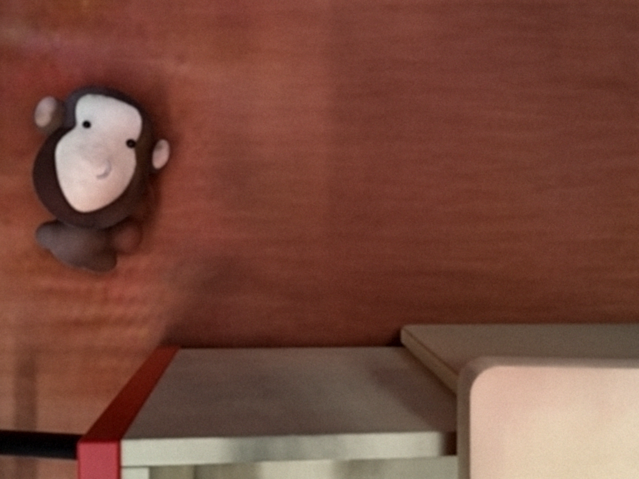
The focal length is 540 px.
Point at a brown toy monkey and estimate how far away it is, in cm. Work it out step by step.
Location: (108, 160)
Edge pixels: (99, 273), (101, 86)
Span in pixels = √((101 - 99)² + (273 - 86)²) = 187 px
Physical span ≈ 6.2 cm
Distance from the camera = focal length × physical span / span in pixels = 540 × 6.2 / 187 = 17.9 cm
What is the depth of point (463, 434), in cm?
11.7
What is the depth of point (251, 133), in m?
0.205
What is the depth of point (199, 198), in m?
0.204
